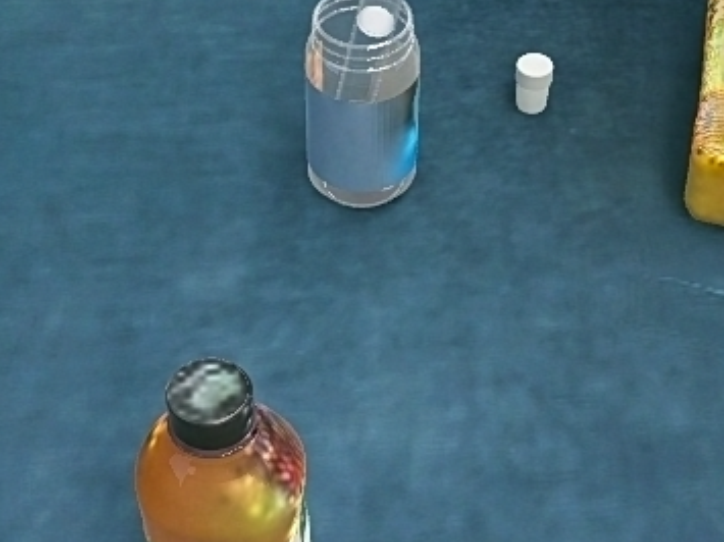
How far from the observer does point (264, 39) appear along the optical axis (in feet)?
3.407

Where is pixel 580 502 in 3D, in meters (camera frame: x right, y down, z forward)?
(0.101, 0.107, 0.807)

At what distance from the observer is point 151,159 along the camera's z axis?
3.168ft

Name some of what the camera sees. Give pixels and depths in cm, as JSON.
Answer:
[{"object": "clear jar", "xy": [357, 90], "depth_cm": 87.0}]

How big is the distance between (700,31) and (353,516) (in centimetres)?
41.1

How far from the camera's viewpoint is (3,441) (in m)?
0.830

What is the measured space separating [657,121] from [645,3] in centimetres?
10.9

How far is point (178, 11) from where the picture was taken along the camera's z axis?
105.7 centimetres

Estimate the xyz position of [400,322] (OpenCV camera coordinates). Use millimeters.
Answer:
(20, 26, 883)

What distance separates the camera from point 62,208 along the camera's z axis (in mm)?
939

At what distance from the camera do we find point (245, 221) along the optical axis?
93.3cm

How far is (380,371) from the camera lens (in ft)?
2.823

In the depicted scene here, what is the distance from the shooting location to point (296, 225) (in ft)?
3.054

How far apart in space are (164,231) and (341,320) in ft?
0.376

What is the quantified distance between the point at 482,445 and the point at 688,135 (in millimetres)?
254
